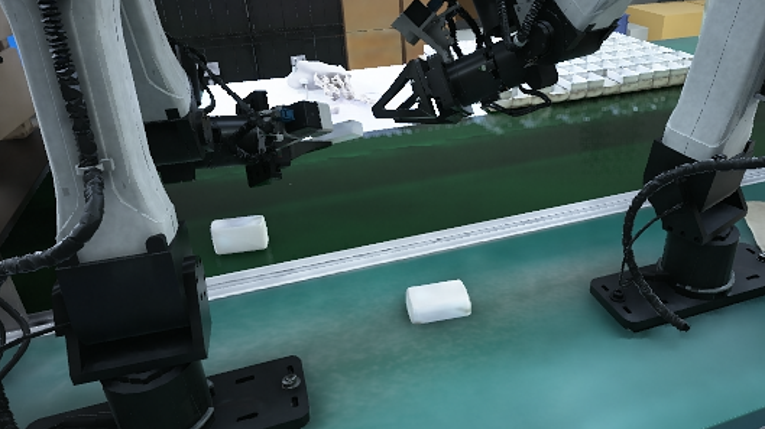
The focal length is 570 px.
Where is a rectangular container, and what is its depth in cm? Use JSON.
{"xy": [422, 301], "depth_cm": 54.0}
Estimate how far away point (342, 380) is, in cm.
47.6
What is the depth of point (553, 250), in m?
0.645
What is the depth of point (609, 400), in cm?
45.2
